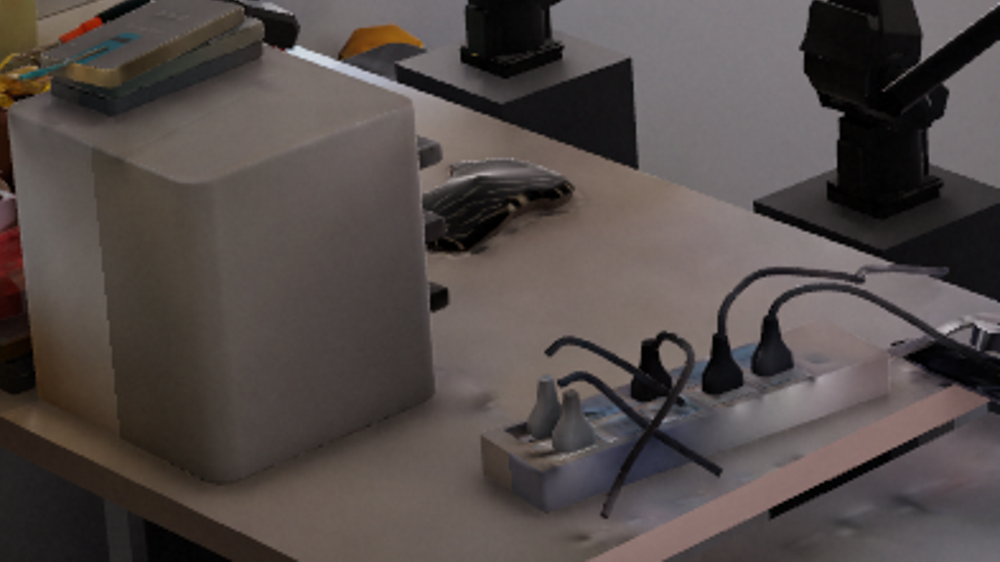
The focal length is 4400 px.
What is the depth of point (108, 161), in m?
2.924
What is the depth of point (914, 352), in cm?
301.2
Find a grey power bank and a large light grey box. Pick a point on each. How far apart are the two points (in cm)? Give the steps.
Grey power bank: pixel (166, 26), depth ≈ 302.7 cm
Large light grey box: pixel (281, 288), depth ≈ 292.1 cm
Difference across the image ≈ 18.9 cm
Depth difference = 302.7 − 292.1 = 10.6 cm
Distance = √(difference across the image² + depth difference²) = √(18.9² + 10.6²) = 21.7 cm
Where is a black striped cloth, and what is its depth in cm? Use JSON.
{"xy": [479, 197], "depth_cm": 332.6}
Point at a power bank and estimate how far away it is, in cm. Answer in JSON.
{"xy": [67, 90], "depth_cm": 300.9}
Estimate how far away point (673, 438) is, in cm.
288.0
